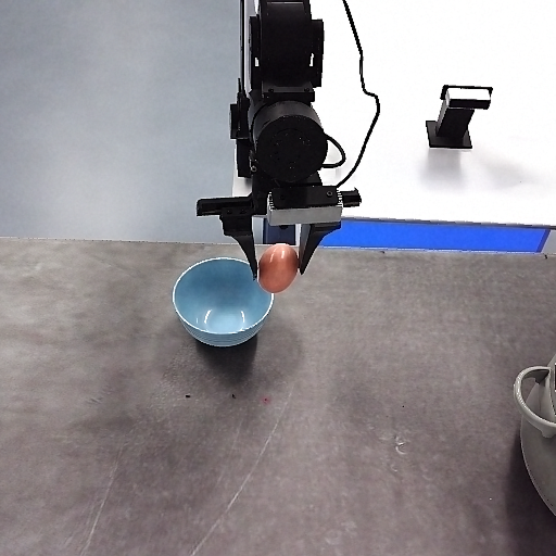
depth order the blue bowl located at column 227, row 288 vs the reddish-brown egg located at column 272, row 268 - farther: The blue bowl.
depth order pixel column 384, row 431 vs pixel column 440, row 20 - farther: Pixel column 440, row 20.
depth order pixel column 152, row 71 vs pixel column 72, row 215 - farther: Pixel column 152, row 71.
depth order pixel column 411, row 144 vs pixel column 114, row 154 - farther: Pixel column 114, row 154.
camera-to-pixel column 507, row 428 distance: 0.854 m.
